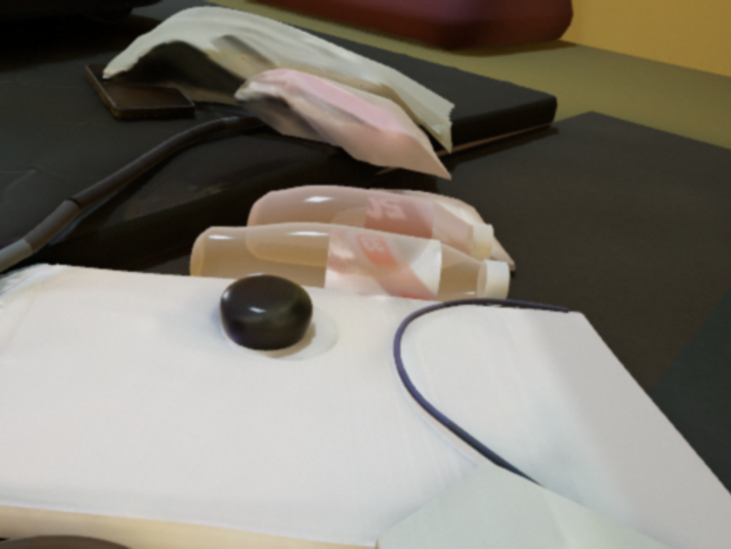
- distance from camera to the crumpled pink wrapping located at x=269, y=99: 55.8 centimeters
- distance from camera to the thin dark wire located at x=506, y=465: 26.8 centimeters
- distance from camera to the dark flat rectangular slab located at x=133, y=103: 57.6 centimeters
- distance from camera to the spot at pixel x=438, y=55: 135.5 centimeters
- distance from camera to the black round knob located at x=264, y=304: 32.9 centimeters
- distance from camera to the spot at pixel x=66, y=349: 31.2 centimeters
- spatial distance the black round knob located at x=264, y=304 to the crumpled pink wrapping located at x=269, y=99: 28.8 centimeters
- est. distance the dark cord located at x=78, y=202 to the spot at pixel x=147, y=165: 8.3 centimeters
